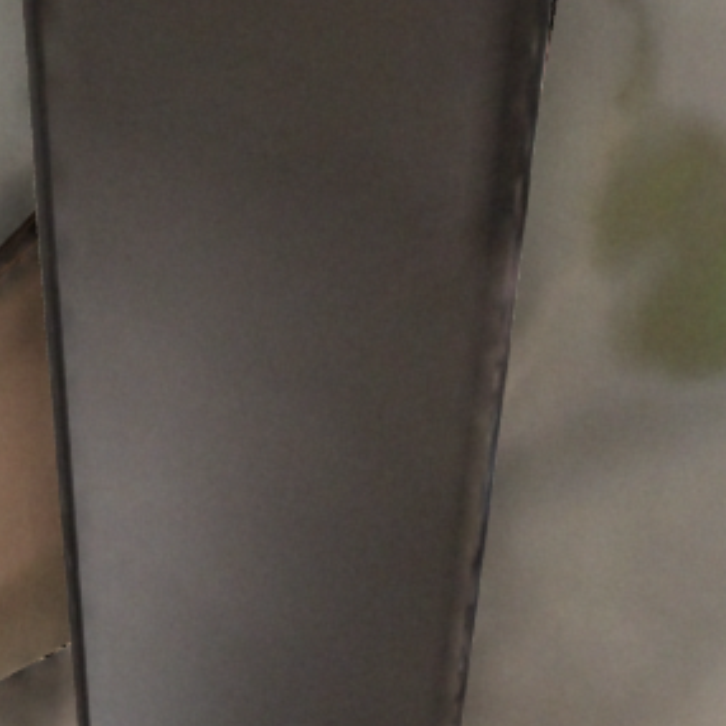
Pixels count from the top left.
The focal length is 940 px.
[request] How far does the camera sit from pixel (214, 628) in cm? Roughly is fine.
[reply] 6
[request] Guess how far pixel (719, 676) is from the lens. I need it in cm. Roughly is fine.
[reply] 9
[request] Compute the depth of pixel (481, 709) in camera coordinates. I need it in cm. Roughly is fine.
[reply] 9
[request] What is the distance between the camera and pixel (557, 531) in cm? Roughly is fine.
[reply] 9
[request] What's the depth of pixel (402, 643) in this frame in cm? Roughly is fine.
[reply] 6
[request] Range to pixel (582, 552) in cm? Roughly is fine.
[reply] 9
